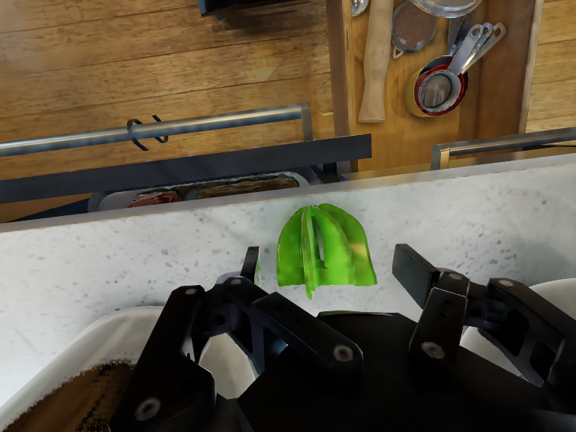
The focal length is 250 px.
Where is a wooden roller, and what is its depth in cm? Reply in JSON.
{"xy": [381, 49], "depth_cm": 38.3}
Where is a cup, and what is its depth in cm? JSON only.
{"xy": [412, 103], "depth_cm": 41.2}
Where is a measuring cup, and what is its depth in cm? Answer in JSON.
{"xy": [442, 92], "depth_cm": 40.9}
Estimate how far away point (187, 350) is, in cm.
8.4
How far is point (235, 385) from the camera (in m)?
0.168
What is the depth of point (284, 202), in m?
0.175
